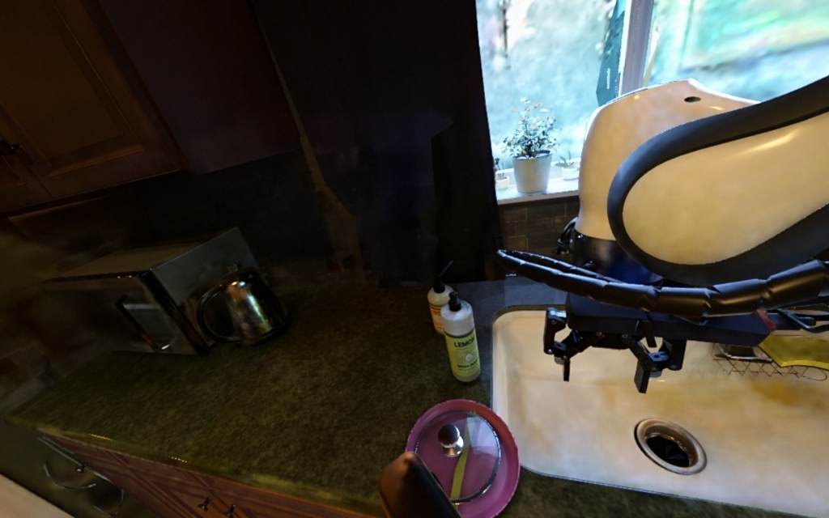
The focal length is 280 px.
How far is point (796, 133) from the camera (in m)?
0.121
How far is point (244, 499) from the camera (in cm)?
67.9
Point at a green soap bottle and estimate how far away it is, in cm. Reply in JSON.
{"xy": [459, 343], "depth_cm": 53.4}
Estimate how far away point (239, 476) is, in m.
0.519
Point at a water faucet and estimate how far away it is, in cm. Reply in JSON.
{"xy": [563, 248], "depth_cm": 57.7}
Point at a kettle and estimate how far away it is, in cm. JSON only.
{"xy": [240, 286], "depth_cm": 78.3}
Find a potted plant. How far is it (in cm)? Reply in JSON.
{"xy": [534, 178], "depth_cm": 70.6}
